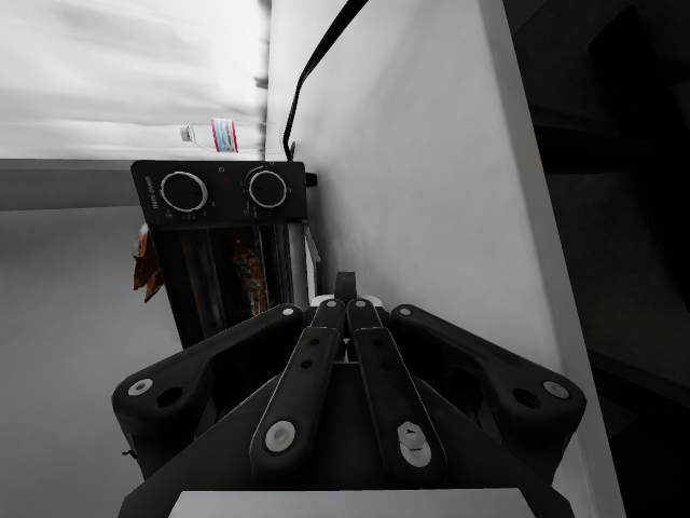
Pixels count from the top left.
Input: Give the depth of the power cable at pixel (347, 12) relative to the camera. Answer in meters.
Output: That's 0.122 meters.
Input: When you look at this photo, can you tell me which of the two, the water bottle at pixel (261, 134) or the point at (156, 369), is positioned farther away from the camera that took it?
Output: The water bottle at pixel (261, 134) is more distant.
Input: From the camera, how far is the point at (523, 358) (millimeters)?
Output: 70 millimeters from the camera.
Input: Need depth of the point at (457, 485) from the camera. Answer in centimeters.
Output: Around 4.3 centimeters.
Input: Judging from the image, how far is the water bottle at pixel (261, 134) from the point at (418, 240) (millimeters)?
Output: It comes to 471 millimeters.
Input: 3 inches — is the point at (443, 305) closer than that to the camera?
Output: No
